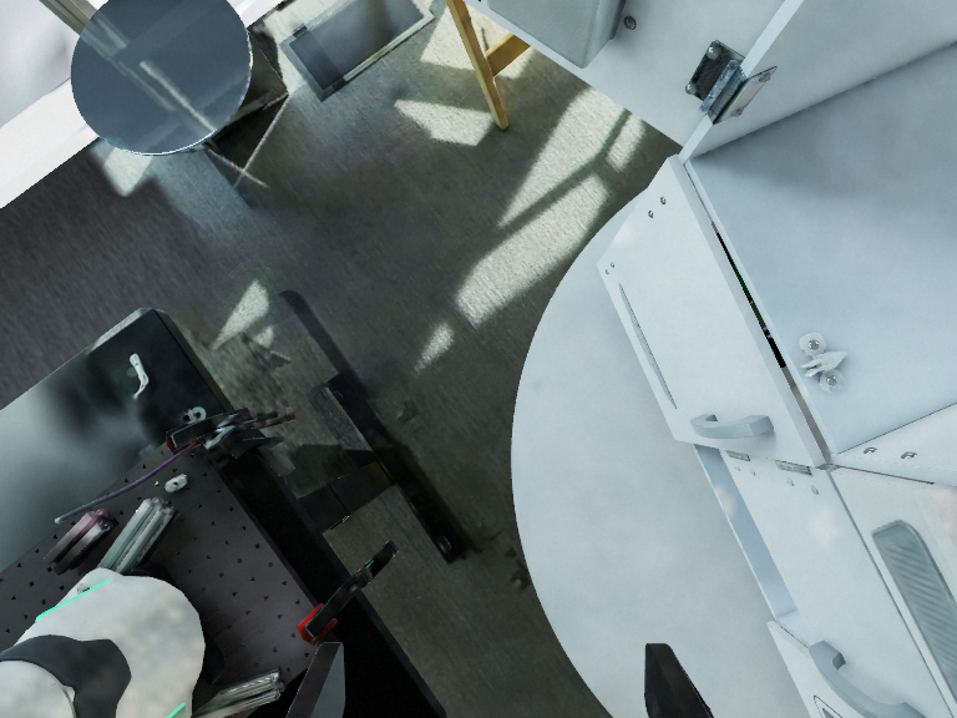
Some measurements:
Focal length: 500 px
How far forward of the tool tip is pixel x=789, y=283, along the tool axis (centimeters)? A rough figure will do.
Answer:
About 23 cm.
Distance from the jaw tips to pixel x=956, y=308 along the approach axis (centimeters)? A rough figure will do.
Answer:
About 21 cm.
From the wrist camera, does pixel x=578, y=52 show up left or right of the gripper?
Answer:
Right.
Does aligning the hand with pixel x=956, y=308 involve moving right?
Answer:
Yes.
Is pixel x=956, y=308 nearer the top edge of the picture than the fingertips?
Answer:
Yes.
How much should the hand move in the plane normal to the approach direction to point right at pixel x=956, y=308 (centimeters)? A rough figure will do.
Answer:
Right by 34 cm; up by 9 cm.
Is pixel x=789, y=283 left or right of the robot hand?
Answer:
Right.
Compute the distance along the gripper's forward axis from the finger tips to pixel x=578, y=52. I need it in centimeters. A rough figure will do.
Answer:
About 20 cm.
